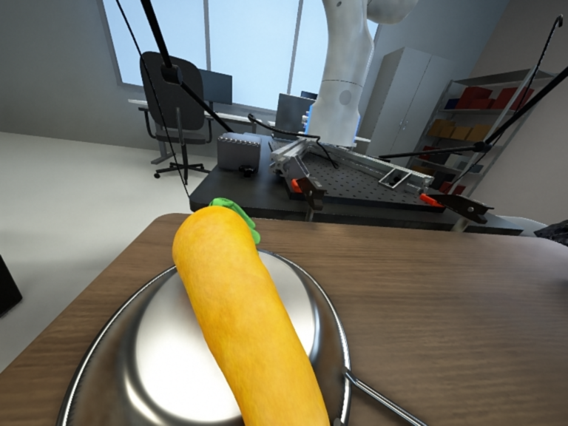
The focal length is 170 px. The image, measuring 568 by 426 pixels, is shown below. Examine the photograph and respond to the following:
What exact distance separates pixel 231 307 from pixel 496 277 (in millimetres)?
281

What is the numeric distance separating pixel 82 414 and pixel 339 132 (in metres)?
0.534

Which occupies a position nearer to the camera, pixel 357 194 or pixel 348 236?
pixel 348 236

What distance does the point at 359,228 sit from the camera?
235mm

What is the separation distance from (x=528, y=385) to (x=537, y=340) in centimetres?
5.2

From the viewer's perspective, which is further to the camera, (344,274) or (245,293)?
(344,274)

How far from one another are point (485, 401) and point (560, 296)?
0.633ft

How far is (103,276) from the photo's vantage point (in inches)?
4.70

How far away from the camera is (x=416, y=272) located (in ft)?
0.568

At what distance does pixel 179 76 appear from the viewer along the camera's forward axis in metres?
0.380

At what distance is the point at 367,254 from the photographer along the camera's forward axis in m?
0.187

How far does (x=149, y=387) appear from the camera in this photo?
0.200 feet

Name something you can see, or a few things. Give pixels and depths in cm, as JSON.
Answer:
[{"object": "black cable", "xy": [286, 132], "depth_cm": 23.6}, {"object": "yellow-orange carrot", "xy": [211, 282], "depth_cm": 6.7}, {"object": "grey box", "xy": [229, 154], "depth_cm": 33.3}]

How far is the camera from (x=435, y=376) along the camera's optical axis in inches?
3.85

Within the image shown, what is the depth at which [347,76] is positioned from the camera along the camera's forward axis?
1.323 feet

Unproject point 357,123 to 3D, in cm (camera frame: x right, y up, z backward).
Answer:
(20.9, 25.6, -48.7)

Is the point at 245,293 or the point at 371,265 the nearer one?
the point at 245,293

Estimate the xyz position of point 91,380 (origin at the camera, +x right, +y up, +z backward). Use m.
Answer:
(-0.079, -0.068, -0.070)
